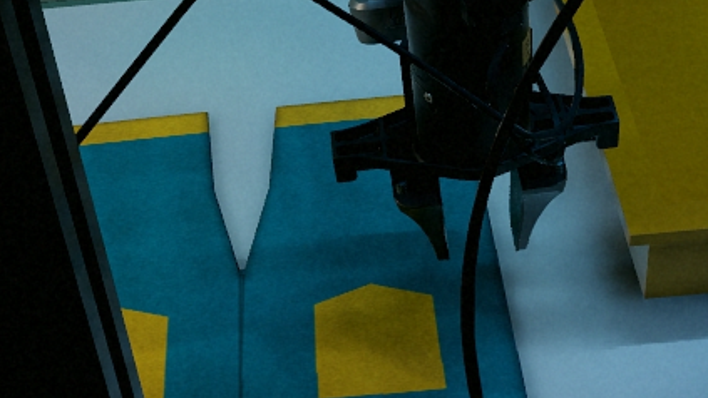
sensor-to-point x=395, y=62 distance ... 37 inches
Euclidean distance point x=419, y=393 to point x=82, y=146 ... 12 inches
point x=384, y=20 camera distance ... 28 inches
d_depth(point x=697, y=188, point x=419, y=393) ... 4 inches
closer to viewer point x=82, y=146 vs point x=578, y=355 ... point x=578, y=355
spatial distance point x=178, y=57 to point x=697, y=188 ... 15 inches
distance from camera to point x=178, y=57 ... 38 inches
